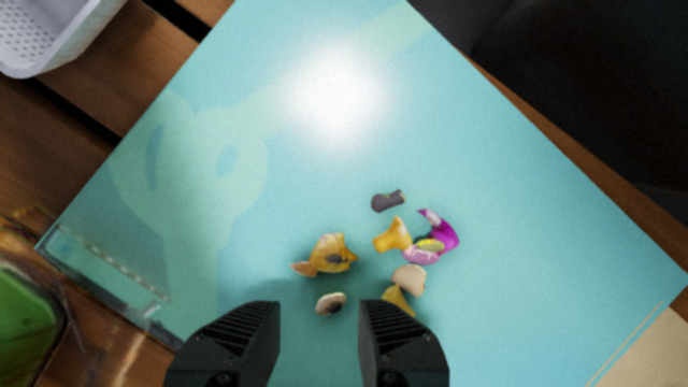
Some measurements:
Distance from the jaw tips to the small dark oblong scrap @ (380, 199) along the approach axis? approx. 0.034 m
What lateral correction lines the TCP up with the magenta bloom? 0.066 m to the right
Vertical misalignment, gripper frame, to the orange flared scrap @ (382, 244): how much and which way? 0.028 m up
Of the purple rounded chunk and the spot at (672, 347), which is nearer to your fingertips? the purple rounded chunk
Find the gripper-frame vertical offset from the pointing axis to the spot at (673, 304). 0.011 m down
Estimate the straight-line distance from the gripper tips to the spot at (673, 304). approx. 0.201 m
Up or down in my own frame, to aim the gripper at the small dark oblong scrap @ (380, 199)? up
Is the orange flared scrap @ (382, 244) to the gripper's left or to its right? right
